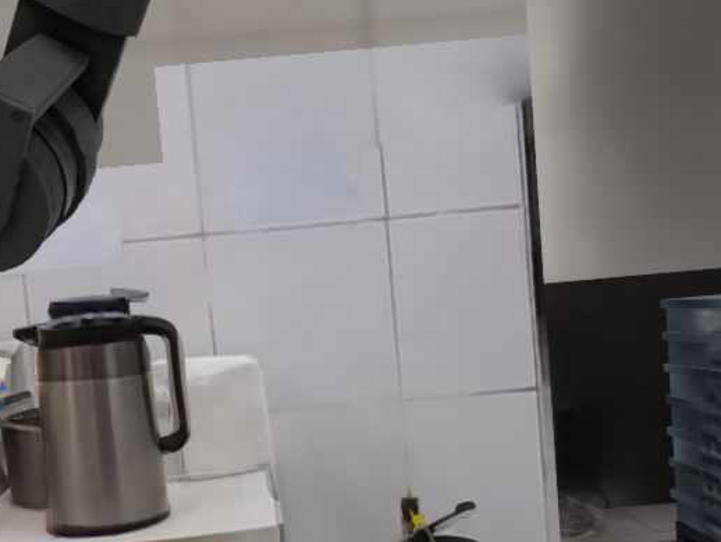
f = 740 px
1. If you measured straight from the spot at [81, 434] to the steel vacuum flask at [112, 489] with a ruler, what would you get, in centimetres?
6.8 centimetres
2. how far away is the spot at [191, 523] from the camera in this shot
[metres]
0.753 metres
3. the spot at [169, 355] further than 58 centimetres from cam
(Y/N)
Y
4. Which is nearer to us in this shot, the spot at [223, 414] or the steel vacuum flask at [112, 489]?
the steel vacuum flask at [112, 489]
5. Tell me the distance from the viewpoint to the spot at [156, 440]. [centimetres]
79.5 centimetres
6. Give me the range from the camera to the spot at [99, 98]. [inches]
17.1 inches
